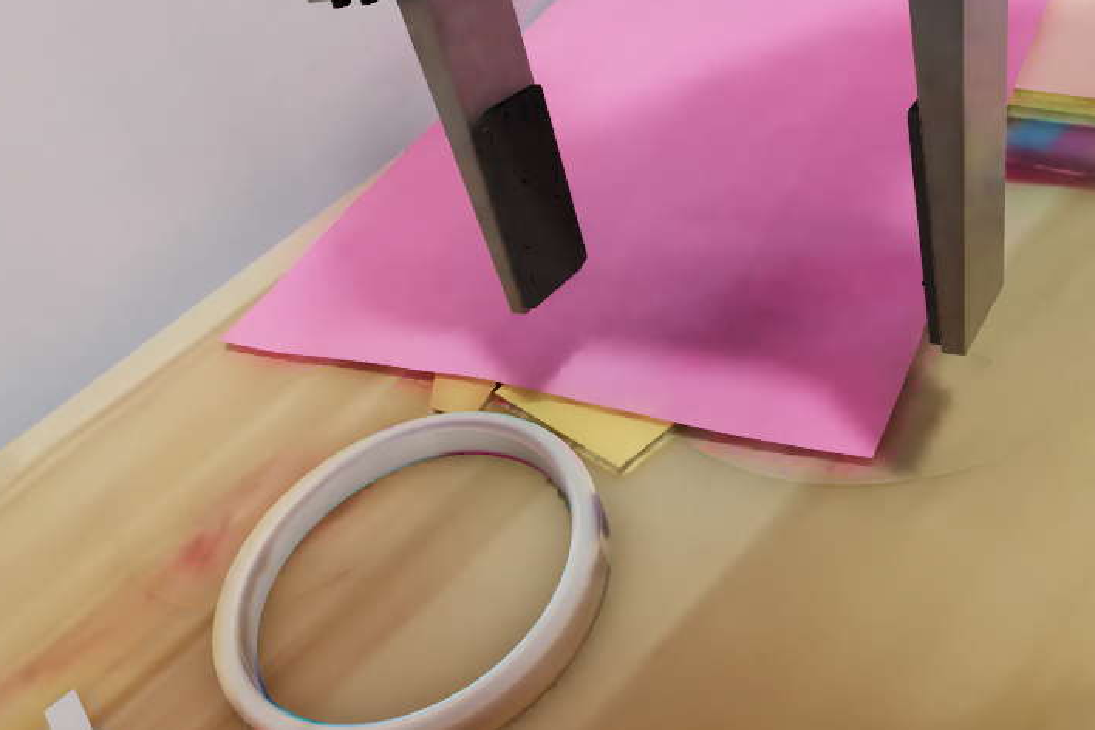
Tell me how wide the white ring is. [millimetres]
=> Roughly 88 millimetres
